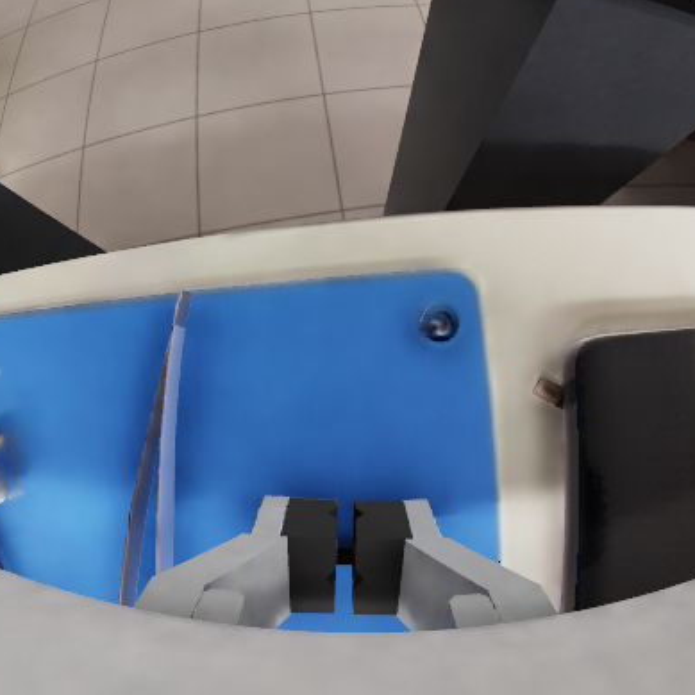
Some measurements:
[request] How far from the camera would you say the tweezers at (174, 354) is? [inches]
[reply] About 3.4 inches.
[request] Hey, which is nearer the camera, the small dark round hardware at (447, 320) or the spot at pixel (31, 15)?
[reply] The small dark round hardware at (447, 320).
[request] Can you tell how far the spot at pixel (531, 372) is from the camera? [inches]
[reply] About 3.8 inches.
[request] Please report the distance between the lens and the spot at pixel (293, 15). [inches]
[reply] About 38.9 inches.
[request] How far away from the viewer does the spot at pixel (92, 229) sit? [inches]
[reply] About 35.8 inches.
[request] what depth is the spot at pixel (97, 588) at
[inches]
[reply] About 3.5 inches.
